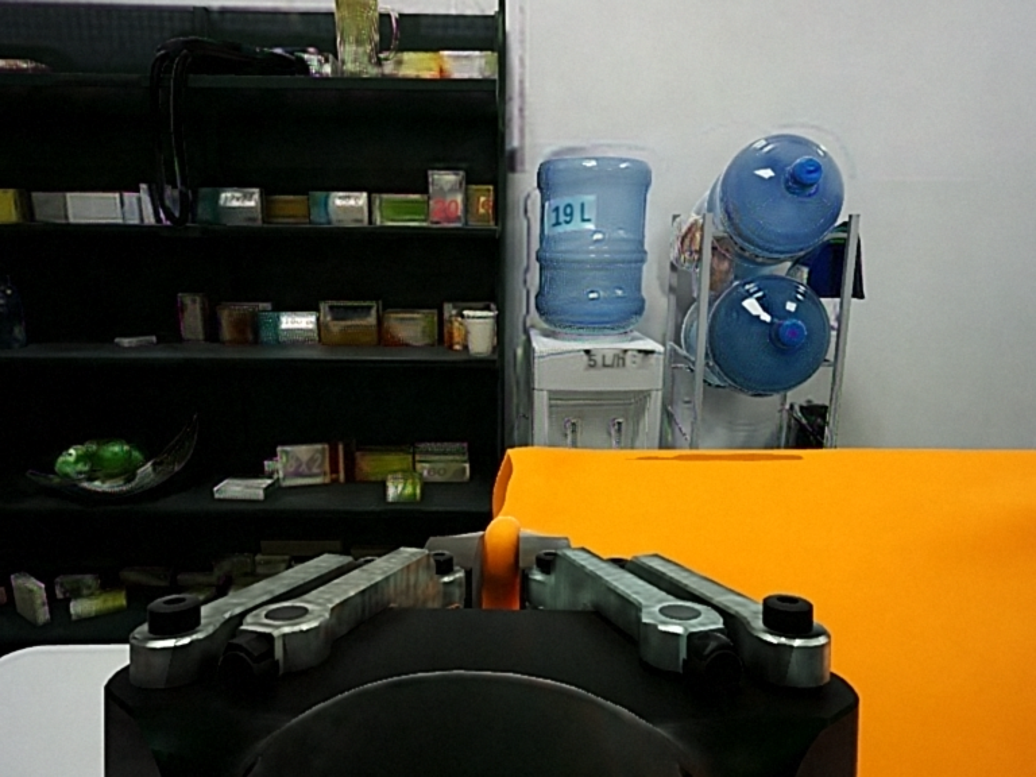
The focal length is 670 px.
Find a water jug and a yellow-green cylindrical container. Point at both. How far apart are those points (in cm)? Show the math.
Water jug: at (762, 321), depth ≈ 151.7 cm
Yellow-green cylindrical container: at (362, 39), depth ≈ 143.3 cm
Offset across the image ≈ 106.1 cm
Depth offset = 151.7 - 143.3 = 8.4 cm
Distance = √(offset across the image² + depth offset²) = √(106.1² + 8.4²) = 106.4 cm
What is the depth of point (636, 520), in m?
0.24
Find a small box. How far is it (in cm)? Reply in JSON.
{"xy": [451, 192], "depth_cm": 164.1}
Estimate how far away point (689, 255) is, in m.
1.57
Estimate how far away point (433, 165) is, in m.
1.84
